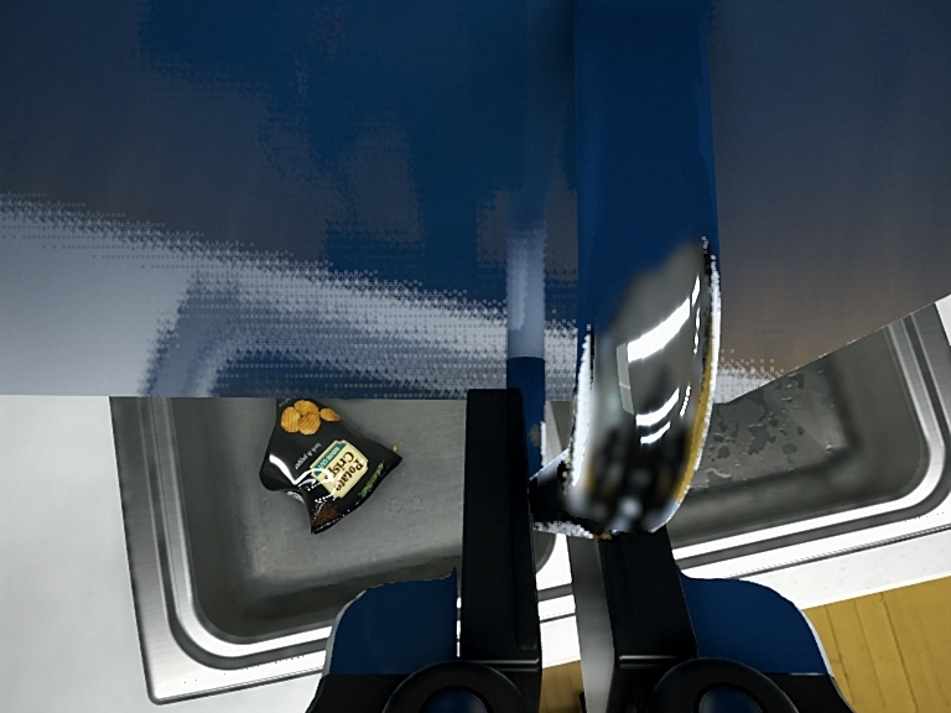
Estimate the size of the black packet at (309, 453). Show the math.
Actual size ≈ 13.3 cm
Endpoints: (274, 422), (364, 502)
Size in the image = sqrt((364 - 274)^2 + (502 - 422)^2) = 120 px
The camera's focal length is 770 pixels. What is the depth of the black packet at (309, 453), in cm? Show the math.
Depth = focal length * actual size / size in the image = 770 * 13.3 / 120 = 85.3 cm
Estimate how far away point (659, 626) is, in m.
0.067
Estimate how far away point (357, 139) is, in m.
0.061
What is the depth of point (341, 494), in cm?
83.6
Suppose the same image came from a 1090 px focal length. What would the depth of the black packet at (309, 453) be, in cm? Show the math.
Depth = focal length * actual size / size in the image = 1090 * 13.3 / 120 = 120.8 cm
